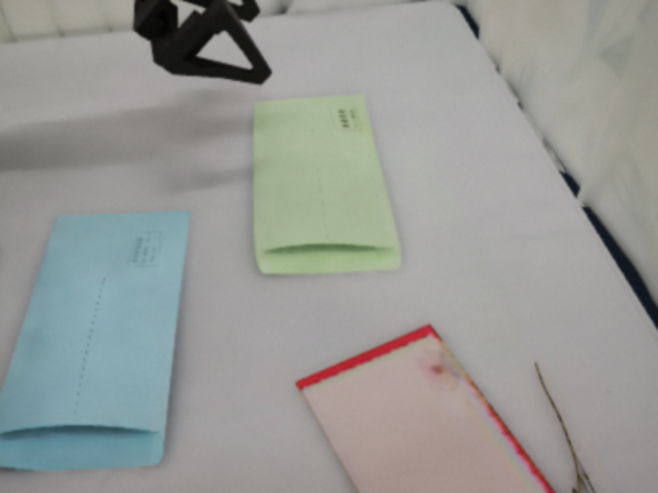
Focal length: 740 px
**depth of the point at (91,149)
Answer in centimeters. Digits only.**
68.6

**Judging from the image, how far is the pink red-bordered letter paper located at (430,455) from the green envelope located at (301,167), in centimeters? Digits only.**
28.3

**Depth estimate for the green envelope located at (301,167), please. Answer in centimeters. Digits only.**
64.0

